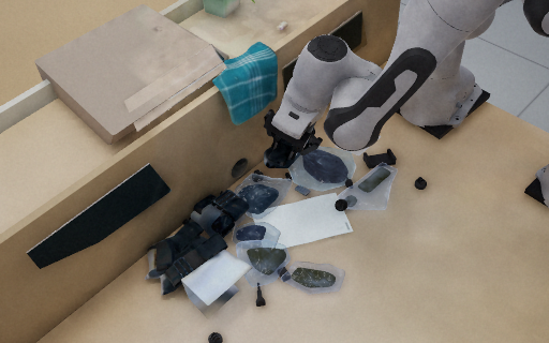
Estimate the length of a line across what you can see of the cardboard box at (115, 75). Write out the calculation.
True size ≈ 28.9 cm
Edges: (69, 108), (183, 27)
Size in the image = sqrt((183 - 69)^2 + (108 - 27)^2) = 140 px
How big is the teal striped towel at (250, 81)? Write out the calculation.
True size ≈ 12.2 cm
Edges: (236, 56), (265, 108)
Size in the image = sqrt((265 - 236)^2 + (108 - 56)^2) = 60 px
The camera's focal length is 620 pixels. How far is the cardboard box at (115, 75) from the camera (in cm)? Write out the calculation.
Distance from the camera = focal length * true size / size in the image = 620 * 28.9 / 140 = 128.0 cm
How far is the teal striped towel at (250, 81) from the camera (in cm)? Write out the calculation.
Distance from the camera = focal length * true size / size in the image = 620 * 12.2 / 60 = 126.1 cm
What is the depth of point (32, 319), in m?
1.156
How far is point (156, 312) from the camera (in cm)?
122.4
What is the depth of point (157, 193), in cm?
123.2
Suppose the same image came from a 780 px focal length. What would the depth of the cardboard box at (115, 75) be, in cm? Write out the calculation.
Distance from the camera = focal length * true size / size in the image = 780 * 28.9 / 140 = 161.0 cm
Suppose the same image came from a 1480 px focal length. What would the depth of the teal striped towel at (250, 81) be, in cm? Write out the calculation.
Distance from the camera = focal length * true size / size in the image = 1480 * 12.2 / 60 = 300.9 cm
